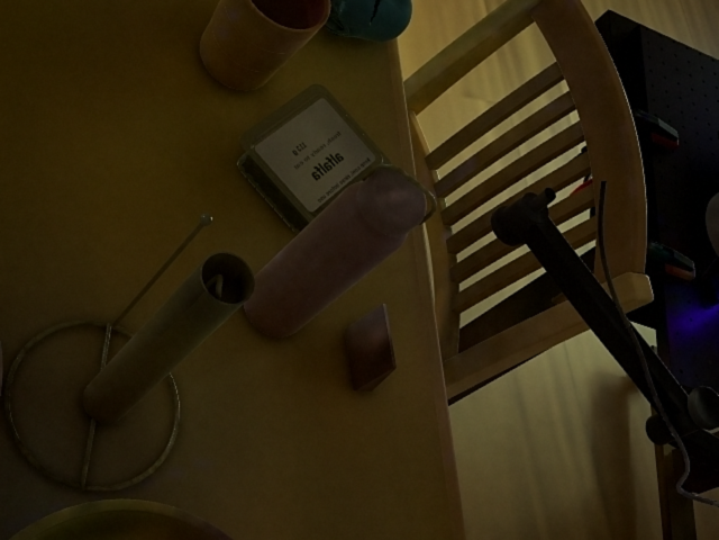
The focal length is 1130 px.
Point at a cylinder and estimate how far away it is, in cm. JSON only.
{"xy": [235, 279], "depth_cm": 82.7}
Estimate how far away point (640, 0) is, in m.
3.033
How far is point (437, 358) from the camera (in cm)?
122.9
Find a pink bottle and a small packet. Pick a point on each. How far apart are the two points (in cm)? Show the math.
Pink bottle: at (303, 272), depth ~ 103.2 cm
Small packet: at (371, 365), depth ~ 113.2 cm
Difference across the image ~ 11.2 cm
Depth difference = 113.2 - 103.2 = 10.0 cm
Straight-line distance = sqrt(difference across the image**2 + depth difference**2) = sqrt(11.2**2 + 10.0**2) = 15.0 cm
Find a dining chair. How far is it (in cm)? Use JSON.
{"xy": [624, 216], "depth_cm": 133.3}
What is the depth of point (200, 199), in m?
1.159
